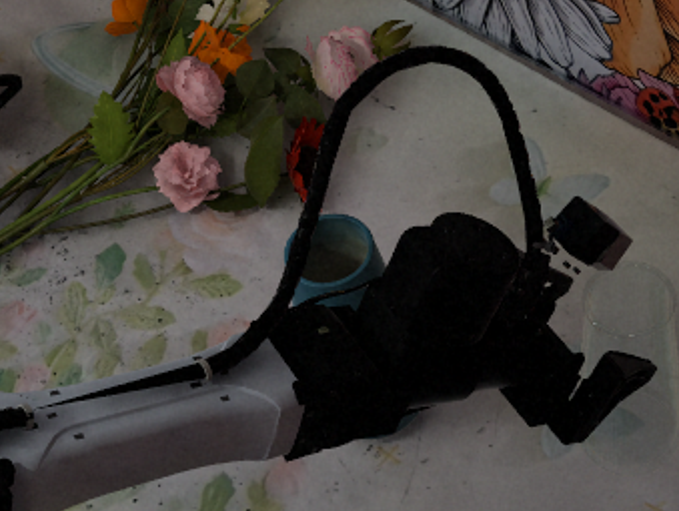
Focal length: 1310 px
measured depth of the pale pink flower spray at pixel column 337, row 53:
131.6cm
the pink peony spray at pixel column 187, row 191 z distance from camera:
129.9cm
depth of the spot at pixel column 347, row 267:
106.5cm
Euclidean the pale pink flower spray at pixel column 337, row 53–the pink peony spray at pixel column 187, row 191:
20.3cm
